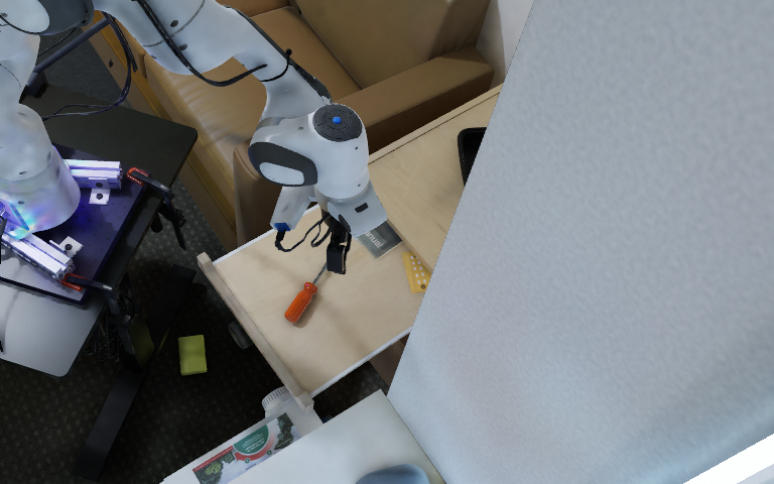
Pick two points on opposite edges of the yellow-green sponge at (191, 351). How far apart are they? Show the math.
Real size ≈ 11.2 cm
Edge pixels: (190, 335), (194, 374)
Apparent size = √((194 − 190)² + (374 − 335)²) = 39 px
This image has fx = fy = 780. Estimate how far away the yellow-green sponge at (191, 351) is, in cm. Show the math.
Distance = focal length × real size / apparent size = 780 × 11.2 / 39 = 224.0 cm
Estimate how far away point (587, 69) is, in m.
0.597
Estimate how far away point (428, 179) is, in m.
1.705
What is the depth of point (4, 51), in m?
1.080
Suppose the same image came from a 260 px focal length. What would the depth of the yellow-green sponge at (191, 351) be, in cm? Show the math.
Distance = focal length × real size / apparent size = 260 × 11.2 / 39 = 74.7 cm
